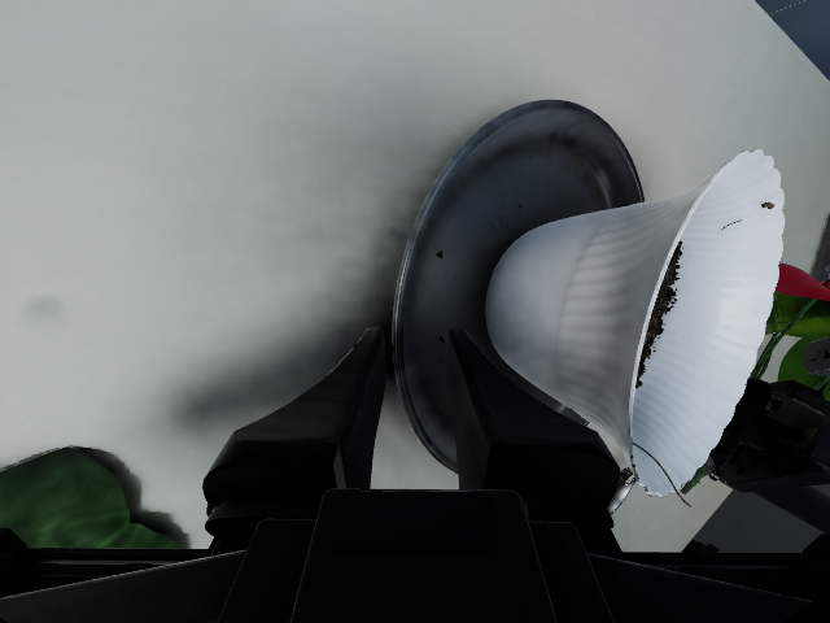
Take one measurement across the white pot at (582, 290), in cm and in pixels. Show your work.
Physical size ≈ 12.3 cm
Edges: (522, 236), (759, 348)
Size in pixels = sqrt((759 - 522)^2 + (348 - 236)^2) = 262 px
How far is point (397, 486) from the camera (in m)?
0.167
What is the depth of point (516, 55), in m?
0.153
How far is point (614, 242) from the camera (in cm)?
11.2
